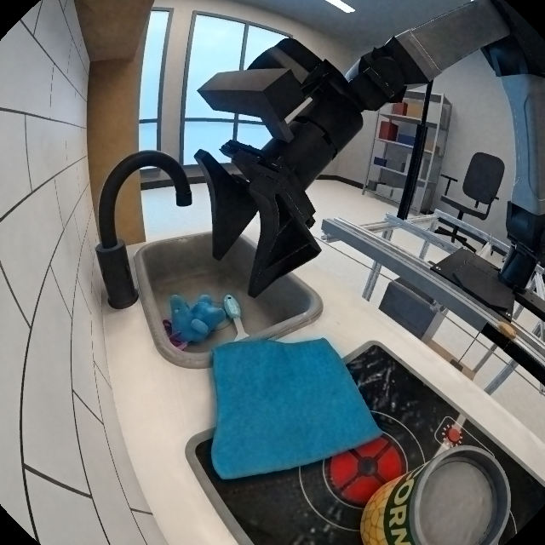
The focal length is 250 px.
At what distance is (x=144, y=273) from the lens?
0.895ft

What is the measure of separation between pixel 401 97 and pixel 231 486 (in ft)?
1.064

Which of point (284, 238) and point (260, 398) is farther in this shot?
point (284, 238)

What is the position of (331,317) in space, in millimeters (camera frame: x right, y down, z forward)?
(62, 47, 251)

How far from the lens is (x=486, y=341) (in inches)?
37.14

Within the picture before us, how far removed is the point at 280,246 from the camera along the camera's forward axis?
0.697 ft

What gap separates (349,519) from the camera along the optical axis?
0.279ft

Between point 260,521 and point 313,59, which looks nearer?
point 260,521

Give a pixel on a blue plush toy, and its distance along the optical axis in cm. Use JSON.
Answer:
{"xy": [205, 317], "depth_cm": 27.9}

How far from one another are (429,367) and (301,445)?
0.153m

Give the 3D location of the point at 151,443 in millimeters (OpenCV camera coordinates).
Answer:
(-79, 111, 120)

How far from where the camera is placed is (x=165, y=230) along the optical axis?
1687 mm

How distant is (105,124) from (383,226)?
1.860 feet

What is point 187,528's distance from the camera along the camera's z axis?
7.7cm

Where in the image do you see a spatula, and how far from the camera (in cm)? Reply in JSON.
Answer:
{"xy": [235, 312], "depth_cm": 32.7}

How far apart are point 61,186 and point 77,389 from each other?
0.134 m

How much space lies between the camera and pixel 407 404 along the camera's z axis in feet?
0.516

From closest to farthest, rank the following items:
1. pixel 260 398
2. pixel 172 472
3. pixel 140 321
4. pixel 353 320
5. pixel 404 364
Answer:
pixel 172 472, pixel 260 398, pixel 404 364, pixel 140 321, pixel 353 320

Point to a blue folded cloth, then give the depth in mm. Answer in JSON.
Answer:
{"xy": [278, 389], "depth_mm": 159}

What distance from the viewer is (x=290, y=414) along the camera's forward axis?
14.3 centimetres
